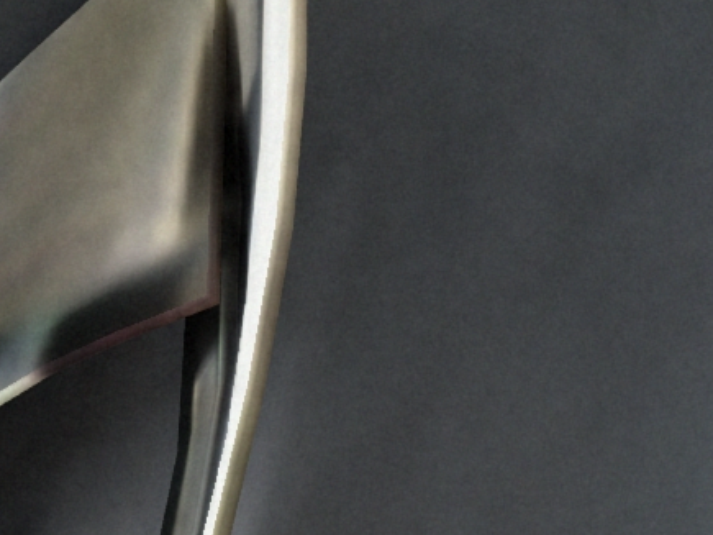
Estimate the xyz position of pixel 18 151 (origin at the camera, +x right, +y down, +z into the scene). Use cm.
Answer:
(-5.2, -1.8, 67.5)

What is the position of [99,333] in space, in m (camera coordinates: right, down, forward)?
(-0.037, 0.009, 0.623)

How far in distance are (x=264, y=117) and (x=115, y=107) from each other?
0.193 feet

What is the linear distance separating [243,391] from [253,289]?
0.037 meters

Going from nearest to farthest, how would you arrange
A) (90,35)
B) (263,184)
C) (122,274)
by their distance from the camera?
(263,184)
(122,274)
(90,35)

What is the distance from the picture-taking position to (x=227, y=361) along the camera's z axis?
0.630m

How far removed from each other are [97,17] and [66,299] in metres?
0.055

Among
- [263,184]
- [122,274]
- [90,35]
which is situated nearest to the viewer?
[263,184]

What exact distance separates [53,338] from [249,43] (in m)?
0.053

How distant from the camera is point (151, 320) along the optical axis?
612 millimetres

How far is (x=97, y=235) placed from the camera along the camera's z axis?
25.10 inches

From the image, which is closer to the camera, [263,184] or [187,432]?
[263,184]

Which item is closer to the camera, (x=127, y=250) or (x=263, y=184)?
(x=263, y=184)

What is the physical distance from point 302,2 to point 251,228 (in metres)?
0.069

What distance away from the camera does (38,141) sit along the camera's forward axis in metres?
0.670

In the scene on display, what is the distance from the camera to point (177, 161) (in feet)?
2.056

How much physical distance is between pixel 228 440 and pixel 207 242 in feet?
0.165

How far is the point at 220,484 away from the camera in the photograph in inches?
21.96

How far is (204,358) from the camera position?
64.6 cm

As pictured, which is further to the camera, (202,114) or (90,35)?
(90,35)

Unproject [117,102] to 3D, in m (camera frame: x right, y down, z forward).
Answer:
(-0.036, -0.025, 0.652)

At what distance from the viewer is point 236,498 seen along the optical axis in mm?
528

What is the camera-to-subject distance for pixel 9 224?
66.6cm
